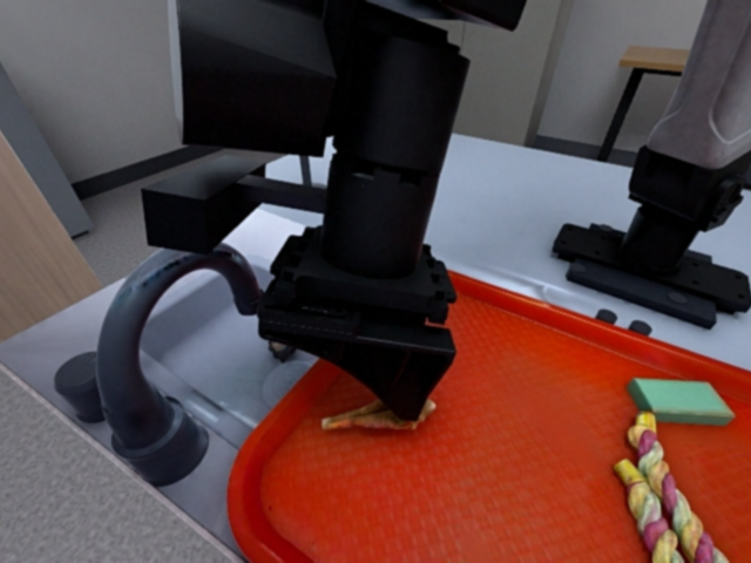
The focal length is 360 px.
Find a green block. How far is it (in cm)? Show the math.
Location: (696, 395)
Endpoints: (679, 423), (681, 381)
Span in pixels = sqrt((681 - 679)^2 + (423 - 381)^2) = 42 px
True span: about 3.4 cm
Depth = focal length * true span / span in pixels = 360 * 3.4 / 42 = 29.1 cm
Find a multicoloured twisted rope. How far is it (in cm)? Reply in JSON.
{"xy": [699, 548], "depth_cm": 20.3}
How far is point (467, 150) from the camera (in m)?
0.761
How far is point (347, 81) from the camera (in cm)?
13.7
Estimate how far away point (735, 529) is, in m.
0.222
